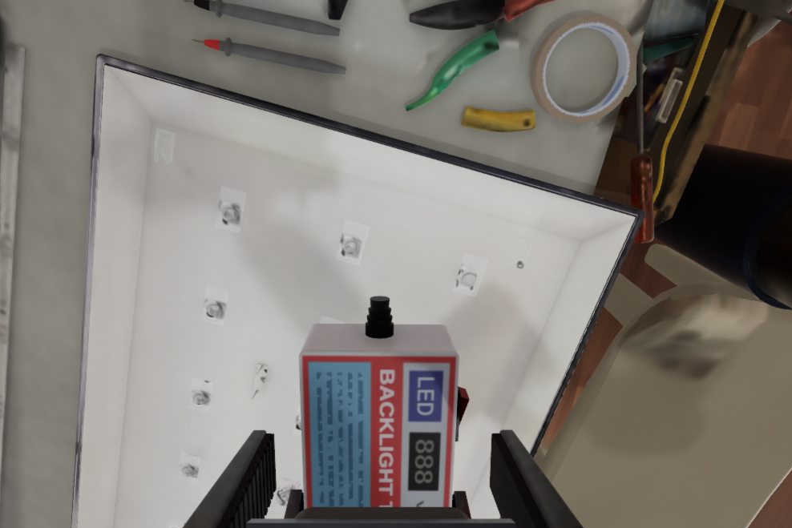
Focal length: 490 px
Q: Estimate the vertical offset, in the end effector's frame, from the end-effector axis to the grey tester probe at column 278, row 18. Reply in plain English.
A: The gripper's vertical error to the grey tester probe at column 278, row 18, expressed in its own frame, is 10 inches up.
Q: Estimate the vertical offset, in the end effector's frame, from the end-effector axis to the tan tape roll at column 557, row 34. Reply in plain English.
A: The gripper's vertical error to the tan tape roll, expressed in its own frame, is 9 inches up.
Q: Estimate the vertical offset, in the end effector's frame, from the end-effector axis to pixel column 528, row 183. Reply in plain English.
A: The gripper's vertical error to pixel column 528, row 183, expressed in its own frame, is 4 inches up.
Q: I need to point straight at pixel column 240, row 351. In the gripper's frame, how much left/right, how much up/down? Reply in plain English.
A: The alignment correction needed for pixel column 240, row 351 in the end effector's frame is 6 inches to the left and 3 inches down.
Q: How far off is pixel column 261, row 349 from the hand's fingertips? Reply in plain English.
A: Pixel column 261, row 349 is located 16 inches from the end effector's fingertips.
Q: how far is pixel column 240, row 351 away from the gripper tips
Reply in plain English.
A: The gap from the gripper tips to pixel column 240, row 351 is around 16 inches.
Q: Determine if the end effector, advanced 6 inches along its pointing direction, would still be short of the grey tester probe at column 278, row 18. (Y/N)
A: Y
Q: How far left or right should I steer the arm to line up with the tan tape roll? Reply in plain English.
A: To be in line with the tan tape roll, the fingertips should slide 6 inches to the right.
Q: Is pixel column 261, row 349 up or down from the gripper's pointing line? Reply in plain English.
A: For pointing at pixel column 261, row 349, the required vertical shift in the gripper frame is down.
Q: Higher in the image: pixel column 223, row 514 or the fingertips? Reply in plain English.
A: In the image, the fingertips appear higher than pixel column 223, row 514.
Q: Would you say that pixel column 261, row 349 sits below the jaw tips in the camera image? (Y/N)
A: N.
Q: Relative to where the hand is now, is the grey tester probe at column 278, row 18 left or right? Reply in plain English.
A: Compared with the jaws, the grey tester probe at column 278, row 18 is off to the left.
